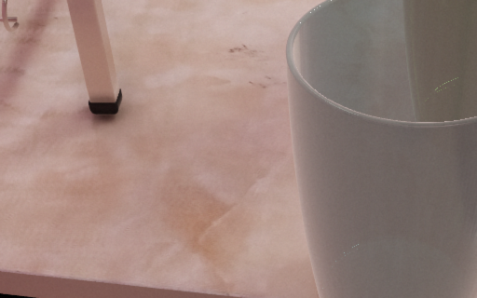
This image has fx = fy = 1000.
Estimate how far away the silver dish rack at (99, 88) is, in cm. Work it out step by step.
True span ≈ 1.5 cm
Edge pixels: (80, 59), (111, 53)
Span in the image = √((111 - 80)² + (59 - 53)²) = 32 px
Depth = focal length · true span / span in the image = 1000 · 1.5 / 32 = 46.9 cm
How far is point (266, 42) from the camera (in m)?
0.522
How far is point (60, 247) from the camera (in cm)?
41.0
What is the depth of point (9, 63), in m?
0.517
